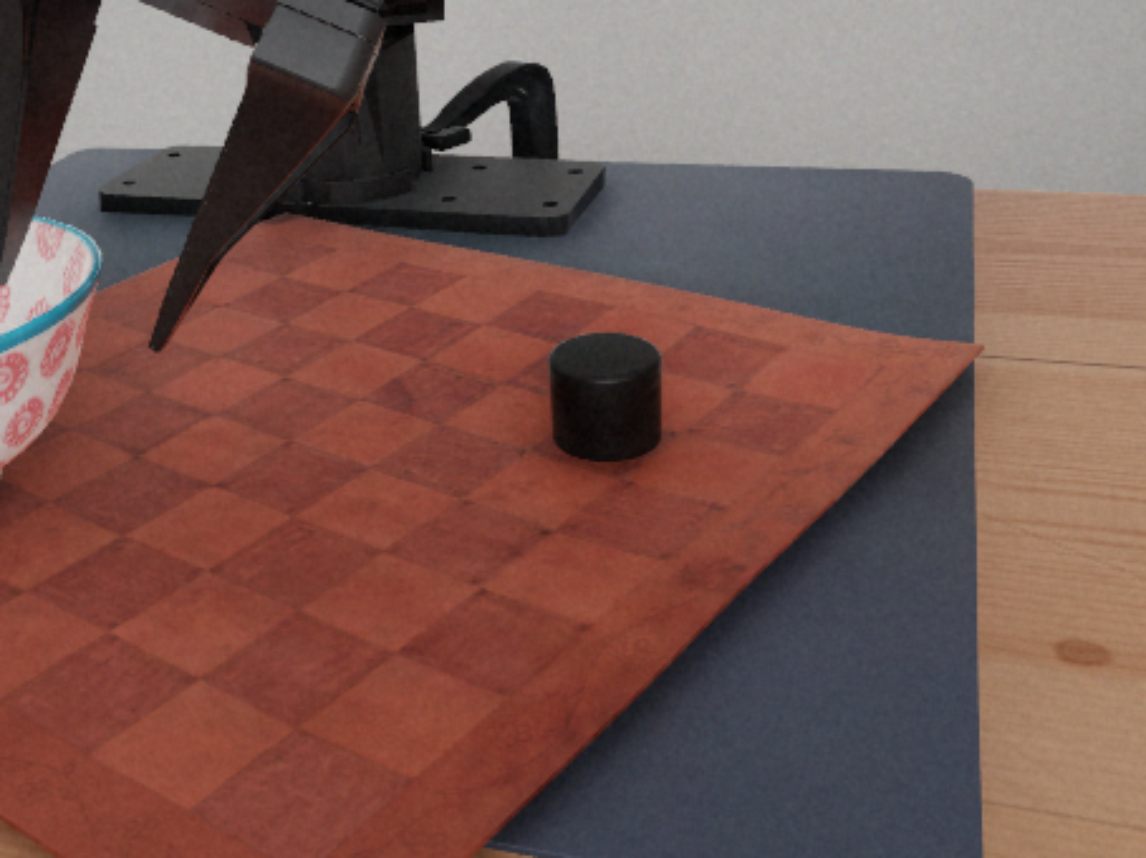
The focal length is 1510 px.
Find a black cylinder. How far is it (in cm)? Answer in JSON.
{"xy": [614, 374], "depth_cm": 37.9}
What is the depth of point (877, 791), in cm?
27.3
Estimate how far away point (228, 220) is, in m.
0.339
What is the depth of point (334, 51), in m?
0.285
